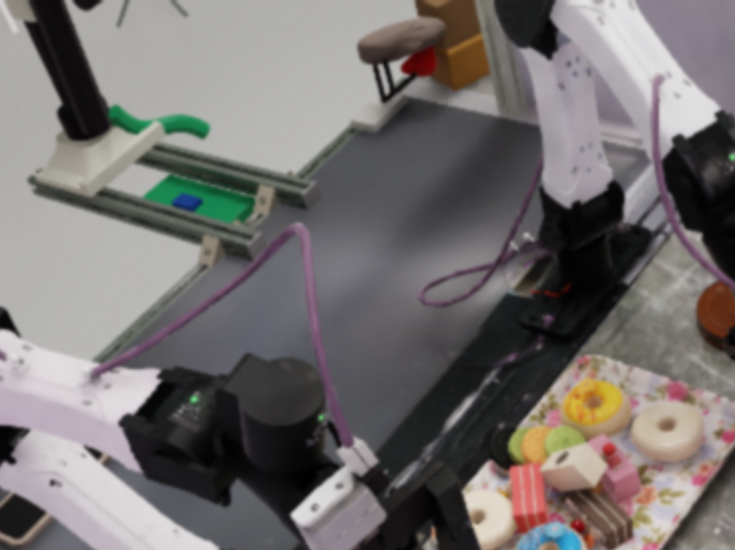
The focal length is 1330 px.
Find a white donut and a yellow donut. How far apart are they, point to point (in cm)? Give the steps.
White donut: at (675, 436), depth ≈ 132.9 cm
Yellow donut: at (583, 414), depth ≈ 137.6 cm
Offset in the image plane ≈ 9.0 cm
Depth offset = 137.6 - 132.9 = 4.7 cm
Distance = sqrt(offset in the image plane^2 + depth offset^2) = sqrt(9.0^2 + 4.7^2) = 10.2 cm
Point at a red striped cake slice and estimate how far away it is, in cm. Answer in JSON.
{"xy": [519, 486], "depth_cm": 132.4}
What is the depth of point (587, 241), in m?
1.469
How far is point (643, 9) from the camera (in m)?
1.632
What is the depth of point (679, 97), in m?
1.183
